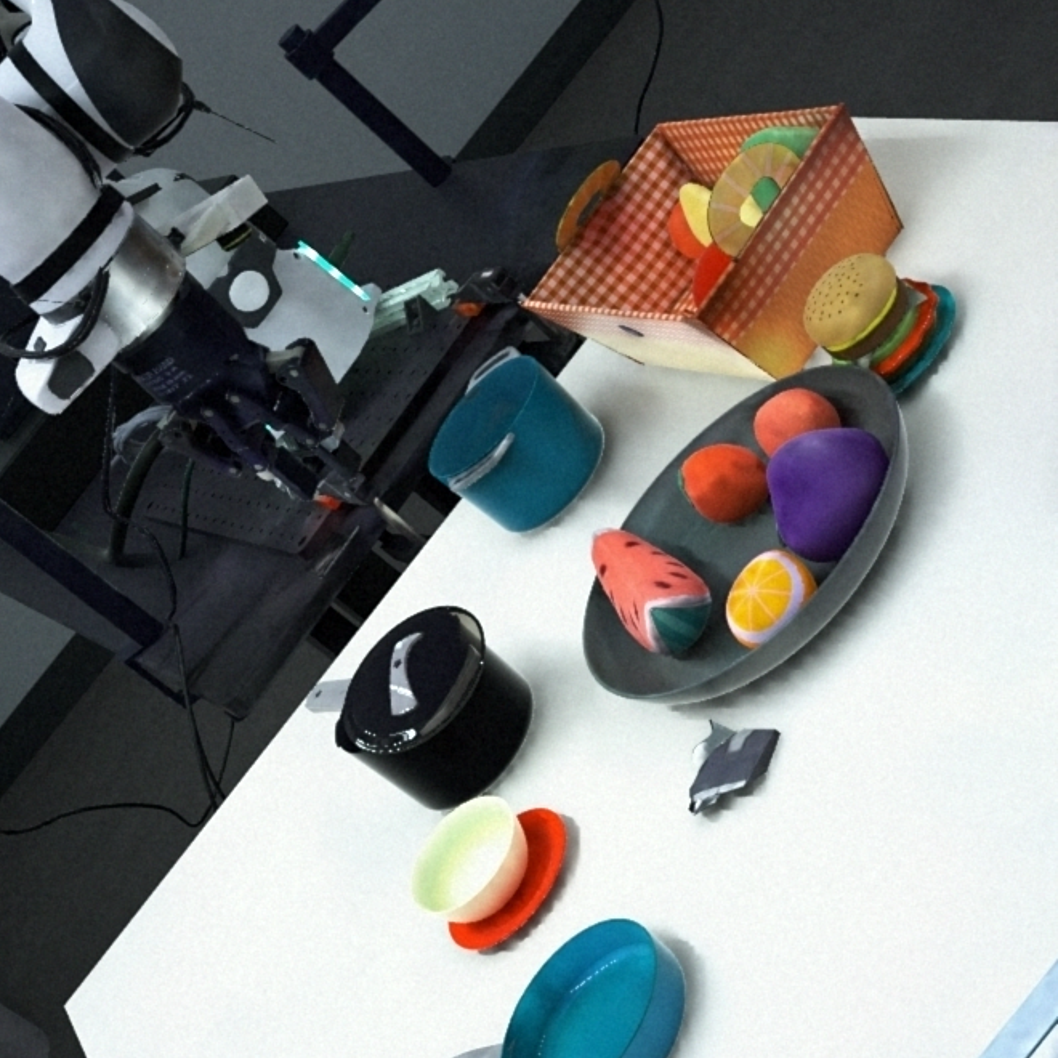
**More than 0.02m wide: is that true of the red watermelon slice? Return a boolean.**
true

**Tell me the distance from the viewpoint to the toy hamburger. (in meters) Digits only.**
1.32

